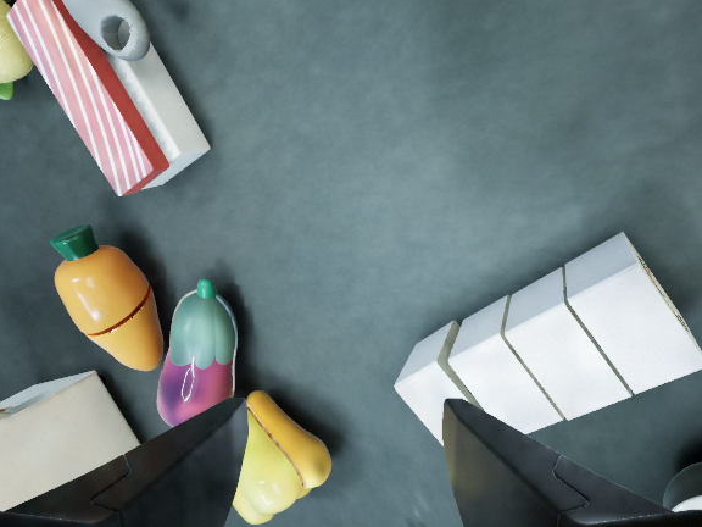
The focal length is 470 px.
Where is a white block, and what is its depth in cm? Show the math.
Position in the image: (611, 286)
Opposite edges: (585, 252), (673, 379)
Size in pixels = √((673 - 585)² + (379 - 252)²) = 155 px
True size ≈ 4.9 cm
Distance = focal length × true size / size in pixels = 470 × 4.9 / 155 = 14.9 cm
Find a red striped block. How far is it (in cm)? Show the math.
Position in the image: (42, 17)
Opposite edges: (58, 101), (112, 67)
Size in pixels = √((112 - 58)² + (101 - 67)²) = 64 px
True size ≈ 2.6 cm
Distance = focal length × true size / size in pixels = 470 × 2.6 / 64 = 19.1 cm
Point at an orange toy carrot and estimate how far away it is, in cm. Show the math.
Position in the image: (109, 295)
Opposite edges: (71, 228), (120, 320)
Size in pixels = √((120 - 71)² + (320 - 228)²) = 104 px
True size ≈ 5.0 cm
Distance = focal length × true size / size in pixels = 470 × 5.0 / 104 = 22.6 cm
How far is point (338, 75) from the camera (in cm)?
17.9
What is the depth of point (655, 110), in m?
0.15
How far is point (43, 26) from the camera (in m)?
0.18
